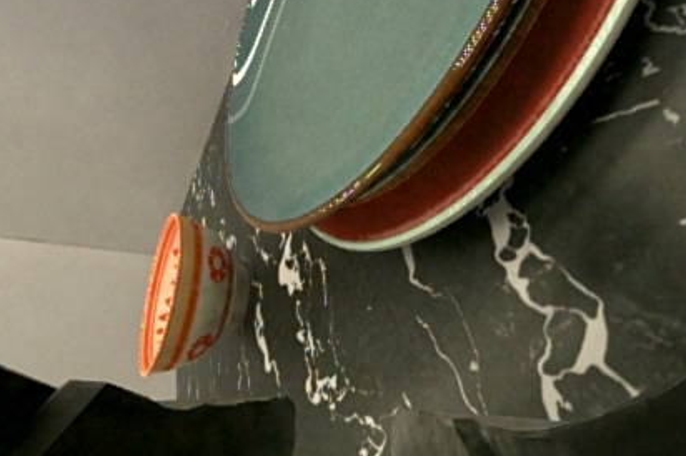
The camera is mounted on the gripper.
Operator: How far does the hand need to go straight ahead to be even with the dark teal plate at (350, 34)? No need to be exact. Say it as you would aloud.
Robot: Twelve centimetres
Operator: Does the hand's line of travel pass the dark teal plate at (350, 34) at a distance of 3 centimetres or less?
Robot: No
Operator: how far in front of the tool tip is the orange bowl at (193, 313), along the approach
No need to be exact. Say it as you would aloud.
Robot: Seventeen centimetres
Operator: In the left-right direction, how far is the orange bowl at (193, 313) from the fingers? No need to be exact. Say it as you would aloud.
Robot: Left by ten centimetres
